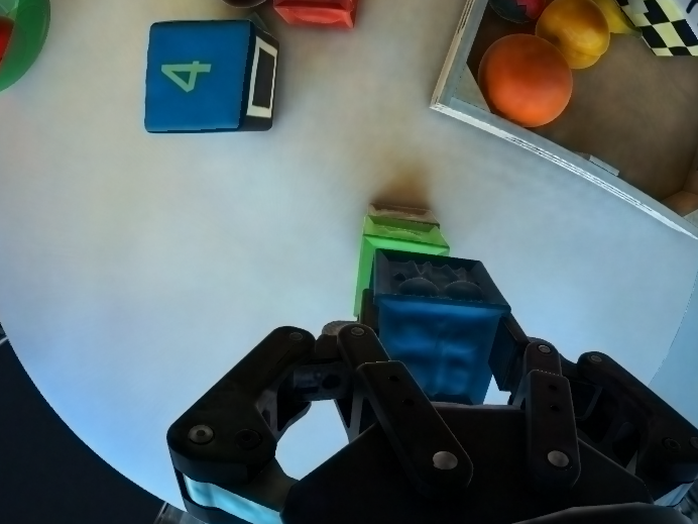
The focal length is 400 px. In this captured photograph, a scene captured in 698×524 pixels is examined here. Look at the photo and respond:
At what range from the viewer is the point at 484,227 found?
340 mm

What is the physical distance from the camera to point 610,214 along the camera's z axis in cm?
32.5

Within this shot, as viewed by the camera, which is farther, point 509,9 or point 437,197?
point 437,197

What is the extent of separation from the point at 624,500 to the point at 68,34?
0.512 m

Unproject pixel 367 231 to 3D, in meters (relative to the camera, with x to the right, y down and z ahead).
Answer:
(0.011, -0.019, 0.247)

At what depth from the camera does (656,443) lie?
7.4 cm

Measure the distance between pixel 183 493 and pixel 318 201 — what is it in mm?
286

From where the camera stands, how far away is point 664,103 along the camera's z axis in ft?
0.914

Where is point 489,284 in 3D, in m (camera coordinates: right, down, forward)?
(0.061, 0.010, 0.168)

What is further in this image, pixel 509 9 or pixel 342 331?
pixel 509 9

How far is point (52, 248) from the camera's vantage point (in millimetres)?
380

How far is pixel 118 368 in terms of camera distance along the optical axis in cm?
42.5

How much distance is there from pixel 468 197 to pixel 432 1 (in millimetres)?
171

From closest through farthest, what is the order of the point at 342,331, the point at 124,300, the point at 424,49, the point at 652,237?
the point at 342,331 < the point at 424,49 < the point at 652,237 < the point at 124,300

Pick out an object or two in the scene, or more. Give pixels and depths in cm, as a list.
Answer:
- round orange fruit (535, 83): 22.8 cm
- hollow block (382, 211): 32.0 cm
- blue patterned cube (229, 66): 23.3 cm

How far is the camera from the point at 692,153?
290 millimetres

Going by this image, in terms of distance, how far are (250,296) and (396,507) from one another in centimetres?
33.0

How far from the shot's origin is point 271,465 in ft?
0.261
